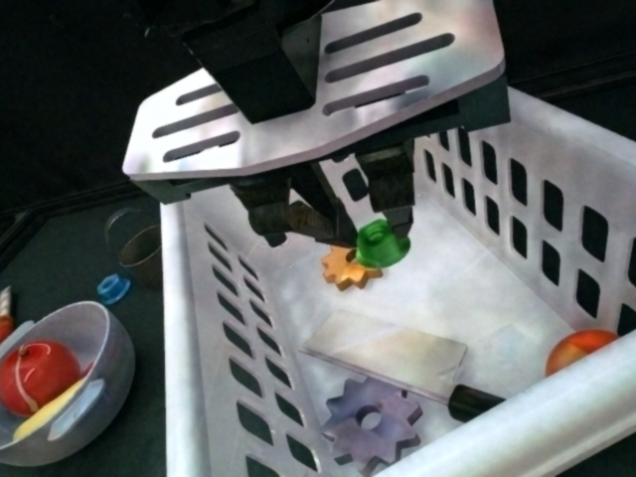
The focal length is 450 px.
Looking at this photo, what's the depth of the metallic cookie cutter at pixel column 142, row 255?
46.3 cm

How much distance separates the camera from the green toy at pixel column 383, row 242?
25.1 cm

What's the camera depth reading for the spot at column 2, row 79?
54.7 cm

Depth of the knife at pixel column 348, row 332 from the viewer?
28.8 cm

